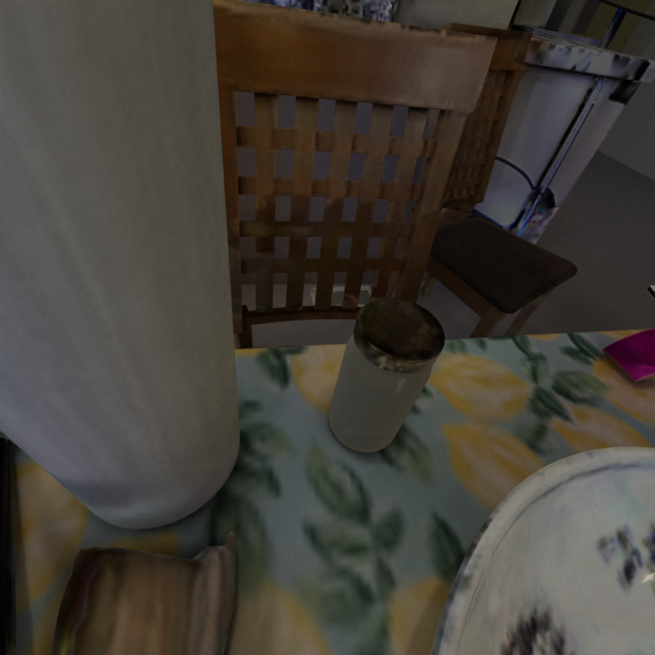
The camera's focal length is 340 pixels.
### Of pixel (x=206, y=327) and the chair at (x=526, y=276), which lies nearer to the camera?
Pixel (x=206, y=327)

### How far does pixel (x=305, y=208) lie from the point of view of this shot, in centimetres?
Roughly 56.4 centimetres

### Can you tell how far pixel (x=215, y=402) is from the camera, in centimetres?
Roughly 15.2 centimetres

